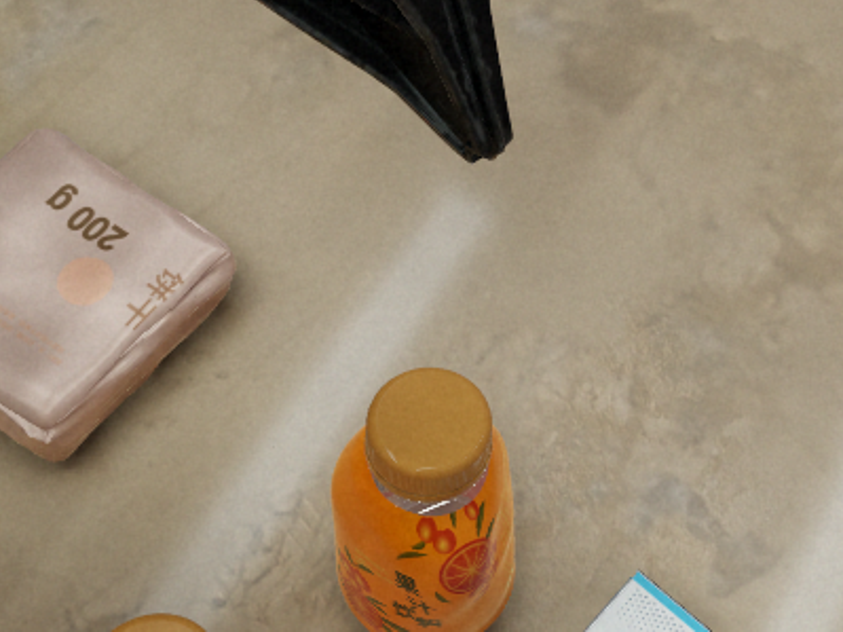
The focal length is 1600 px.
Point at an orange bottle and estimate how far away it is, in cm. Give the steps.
Pixel: (455, 537)
Edge pixels: (333, 528), (513, 528)
Size in the image = 513 - 333 = 180 px
Physical size ≈ 6.1 cm
Distance from the camera = focal length · physical size / size in the image = 1600 · 6.1 / 180 = 54.2 cm
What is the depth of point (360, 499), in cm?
52.3
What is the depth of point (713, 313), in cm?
67.5
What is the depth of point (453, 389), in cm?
51.2
